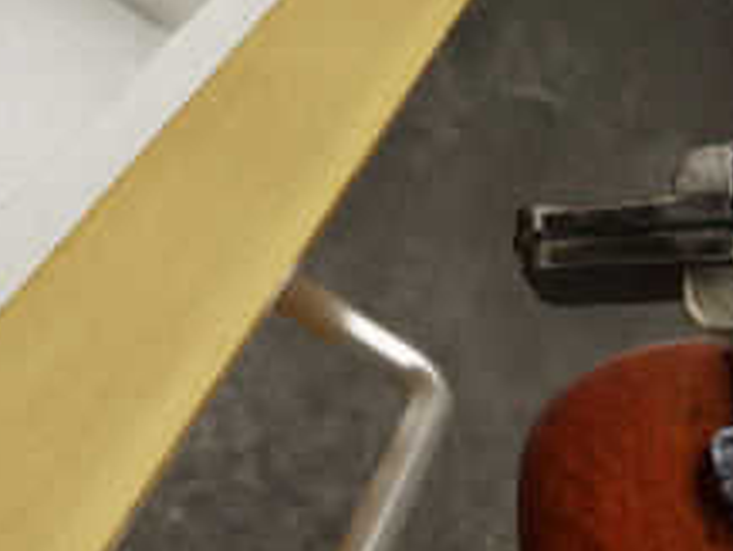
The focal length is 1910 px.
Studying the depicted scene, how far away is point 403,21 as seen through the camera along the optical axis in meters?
0.236

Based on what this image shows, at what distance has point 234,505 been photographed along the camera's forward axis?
1444 millimetres

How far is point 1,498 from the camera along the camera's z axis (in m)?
0.146

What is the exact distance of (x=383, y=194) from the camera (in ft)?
6.125

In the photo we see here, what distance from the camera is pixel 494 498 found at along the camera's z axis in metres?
1.600

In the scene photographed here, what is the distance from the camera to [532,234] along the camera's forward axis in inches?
12.48

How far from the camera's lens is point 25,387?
0.156 meters
